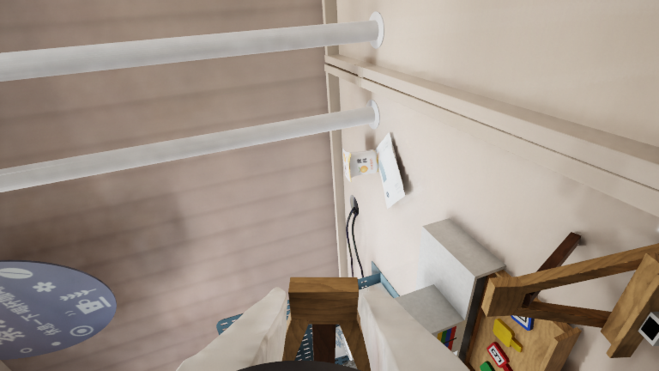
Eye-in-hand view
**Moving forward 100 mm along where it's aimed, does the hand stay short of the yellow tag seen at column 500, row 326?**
yes

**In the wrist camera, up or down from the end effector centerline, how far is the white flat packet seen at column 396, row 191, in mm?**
The white flat packet is 27 mm up.

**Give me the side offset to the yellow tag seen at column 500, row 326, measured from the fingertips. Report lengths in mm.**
Approximately 213 mm to the right.

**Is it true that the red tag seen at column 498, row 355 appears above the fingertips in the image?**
No.

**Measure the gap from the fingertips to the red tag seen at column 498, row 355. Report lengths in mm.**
Roughly 369 mm.

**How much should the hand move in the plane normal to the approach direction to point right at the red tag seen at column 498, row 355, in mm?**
It's 219 mm to the right and 174 mm down in the gripper's frame.

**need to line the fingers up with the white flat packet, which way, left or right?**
Right, I think.

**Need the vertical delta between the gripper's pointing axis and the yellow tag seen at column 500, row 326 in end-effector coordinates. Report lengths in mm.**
You need 129 mm down.

